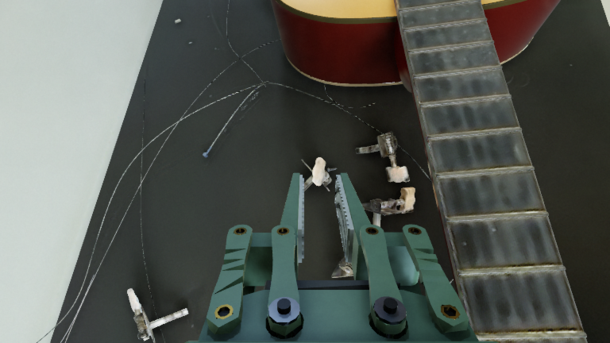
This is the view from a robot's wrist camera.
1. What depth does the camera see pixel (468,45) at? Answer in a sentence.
The camera sees pixel (468,45) at a depth of 20.5cm.
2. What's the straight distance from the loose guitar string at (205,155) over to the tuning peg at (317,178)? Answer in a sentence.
The vector from the loose guitar string at (205,155) to the tuning peg at (317,178) has a length of 12.8cm.
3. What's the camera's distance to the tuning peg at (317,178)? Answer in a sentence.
From the viewpoint of this photo, the tuning peg at (317,178) is 24.6cm away.
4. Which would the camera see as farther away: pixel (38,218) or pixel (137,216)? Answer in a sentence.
Between pixel (38,218) and pixel (137,216), the greater distance from the camera belongs to pixel (137,216).
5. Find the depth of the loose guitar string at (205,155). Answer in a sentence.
The distance from the camera to the loose guitar string at (205,155) comes out to 30.7cm.
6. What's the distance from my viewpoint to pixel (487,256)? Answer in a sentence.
From the viewpoint of this photo, pixel (487,256) is 15.9cm away.
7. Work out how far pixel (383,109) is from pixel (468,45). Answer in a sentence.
Pixel (468,45) lies at a distance from pixel (383,109) of about 10.8cm.
